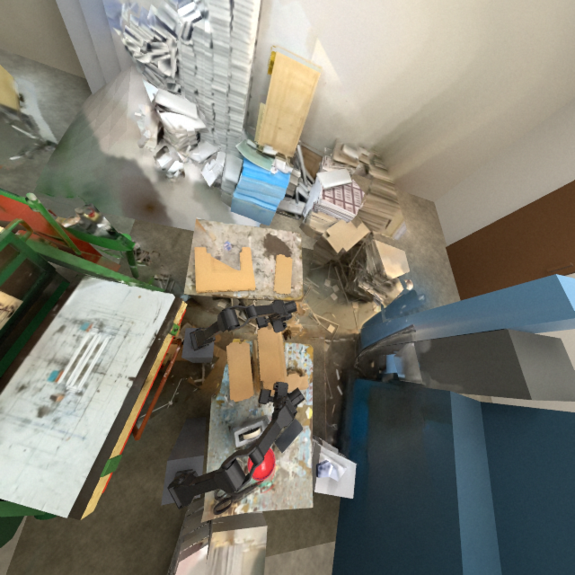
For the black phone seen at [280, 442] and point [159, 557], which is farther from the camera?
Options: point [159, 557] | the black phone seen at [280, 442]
point [159, 557]
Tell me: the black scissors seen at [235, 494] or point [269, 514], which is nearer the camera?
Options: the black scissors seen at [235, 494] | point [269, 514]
the black scissors seen at [235, 494]
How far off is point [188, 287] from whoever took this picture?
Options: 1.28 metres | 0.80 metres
1.28 metres
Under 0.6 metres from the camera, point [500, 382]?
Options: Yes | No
No
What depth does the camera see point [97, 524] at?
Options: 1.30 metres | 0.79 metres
1.30 metres
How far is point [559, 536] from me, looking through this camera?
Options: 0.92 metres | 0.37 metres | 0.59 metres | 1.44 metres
0.92 metres
